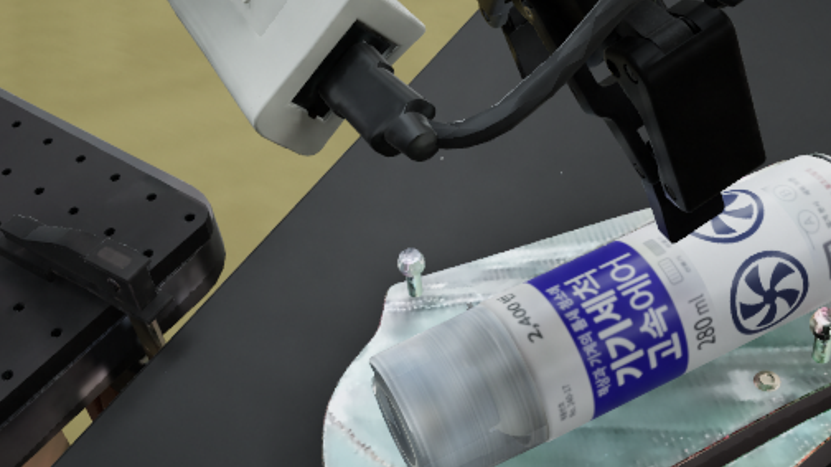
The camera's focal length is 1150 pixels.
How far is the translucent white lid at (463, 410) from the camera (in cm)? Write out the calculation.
Real size ≈ 5.6 cm
Endpoints: (424, 332), (491, 466)
Apparent size = sqrt((491 - 424)^2 + (466 - 332)^2) = 150 px
Distance from the camera = focal length * real size / apparent size = 1150 * 5.6 / 150 = 42.9 cm
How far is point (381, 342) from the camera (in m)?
0.52
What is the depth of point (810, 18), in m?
0.67
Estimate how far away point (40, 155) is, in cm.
65.2
